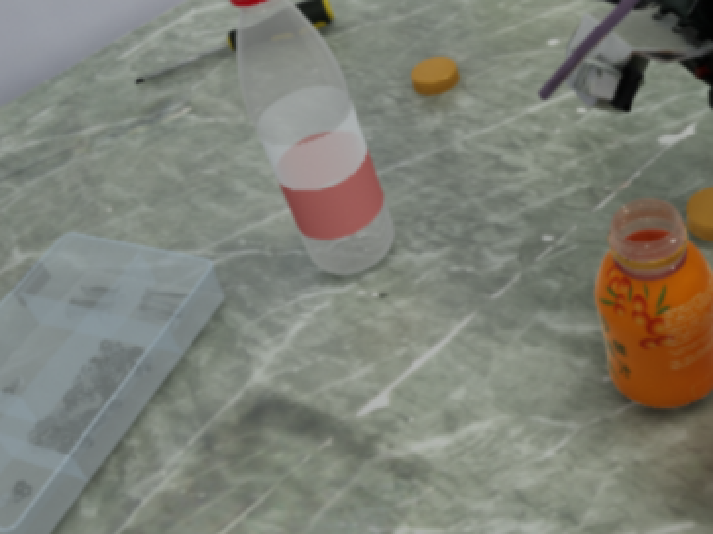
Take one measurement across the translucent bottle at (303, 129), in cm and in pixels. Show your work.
True size ≈ 6.1 cm
Edges: (263, 146), (354, 110)
Apparent size = sqrt((354 - 263)^2 + (146 - 110)^2) = 98 px
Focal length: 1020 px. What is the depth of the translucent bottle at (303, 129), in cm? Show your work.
Distance = focal length * true size / apparent size = 1020 * 6.1 / 98 = 63.5 cm
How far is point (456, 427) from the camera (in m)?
0.58
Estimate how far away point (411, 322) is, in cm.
65.7
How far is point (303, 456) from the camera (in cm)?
59.3
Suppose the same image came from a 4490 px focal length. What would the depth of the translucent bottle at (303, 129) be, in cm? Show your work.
Distance = focal length * true size / apparent size = 4490 * 6.1 / 98 = 279.5 cm
